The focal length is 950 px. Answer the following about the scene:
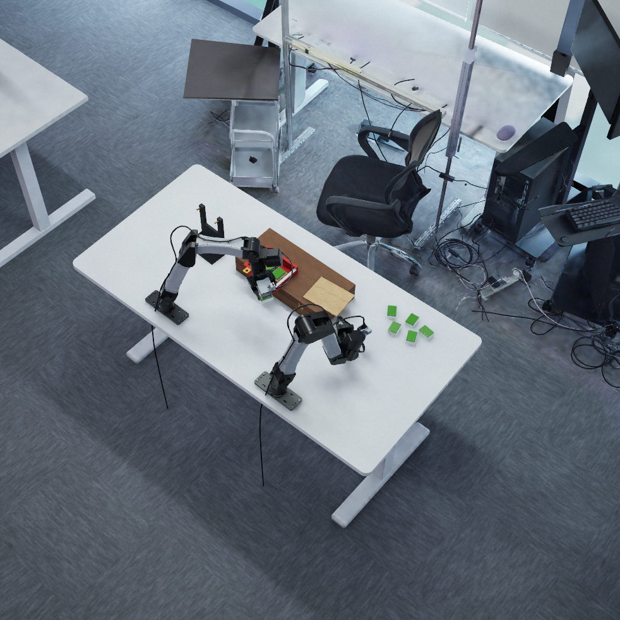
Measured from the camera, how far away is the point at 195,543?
411.9 cm

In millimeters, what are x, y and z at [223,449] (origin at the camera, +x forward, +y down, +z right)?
(4399, 647, -403)

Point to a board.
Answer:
(337, 298)

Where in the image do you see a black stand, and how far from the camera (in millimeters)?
(206, 230), 4132 millimeters

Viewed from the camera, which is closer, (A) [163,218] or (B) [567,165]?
(A) [163,218]

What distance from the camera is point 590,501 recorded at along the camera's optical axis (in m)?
4.270

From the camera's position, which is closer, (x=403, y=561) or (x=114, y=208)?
(x=403, y=561)

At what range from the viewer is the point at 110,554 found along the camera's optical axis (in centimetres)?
408.4

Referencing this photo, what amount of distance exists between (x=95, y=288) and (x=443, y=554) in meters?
2.233

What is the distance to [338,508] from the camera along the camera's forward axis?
165.11 inches

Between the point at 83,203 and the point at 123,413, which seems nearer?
the point at 123,413

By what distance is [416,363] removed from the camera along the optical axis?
12.504 ft

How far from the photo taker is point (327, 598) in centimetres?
398.2

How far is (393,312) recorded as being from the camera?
3929mm

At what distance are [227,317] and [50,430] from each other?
1.147 metres

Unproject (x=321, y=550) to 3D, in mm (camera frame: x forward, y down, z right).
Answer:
(4108, 1045, 51)

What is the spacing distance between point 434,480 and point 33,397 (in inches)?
76.60

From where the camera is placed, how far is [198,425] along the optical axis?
14.679 feet

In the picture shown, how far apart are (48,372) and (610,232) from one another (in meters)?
2.745
